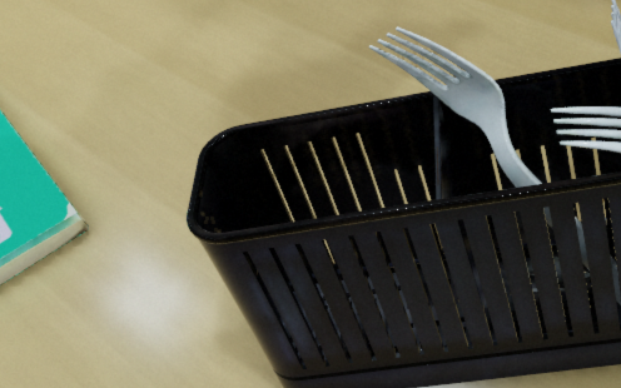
Distance of the spot at column 205, row 200 from the lens? I need it in mm.
Roughly 401 mm from the viewpoint.
Looking at this photo, what's the depth of the spot at column 53, row 88? I need it in mm.
The depth is 697 mm.
Estimate how far the spot at column 205, row 200 lies from the spot at column 237, row 324 in the physical scene. I need it in mm.
Approximately 112 mm.
Depth-wise, which is further back, the spot at column 303, row 333 or the spot at column 237, row 324?
the spot at column 237, row 324
The spot at column 363, row 252 or the spot at column 33, row 180: which one is nearer the camera?
The nearer one is the spot at column 363, row 252.
